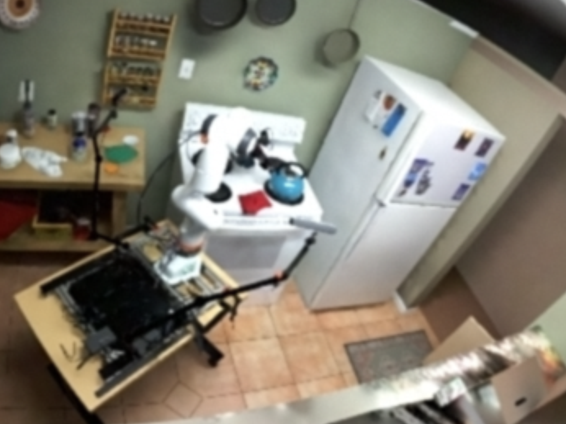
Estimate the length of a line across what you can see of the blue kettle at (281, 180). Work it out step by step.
Real size ≈ 17.8 cm
Edges: (270, 182), (302, 178)
Size in the image = sqrt((302 - 270)^2 + (182 - 178)^2) = 32 px
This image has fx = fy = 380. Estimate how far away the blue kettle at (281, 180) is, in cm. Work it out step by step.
Depth = focal length * real size / size in the image = 380 * 17.8 / 32 = 211.4 cm
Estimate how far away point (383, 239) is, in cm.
238.4
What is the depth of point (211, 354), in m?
2.07
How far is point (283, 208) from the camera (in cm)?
206.2
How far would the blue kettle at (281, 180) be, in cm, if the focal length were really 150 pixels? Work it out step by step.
Depth = focal length * real size / size in the image = 150 * 17.8 / 32 = 83.4 cm
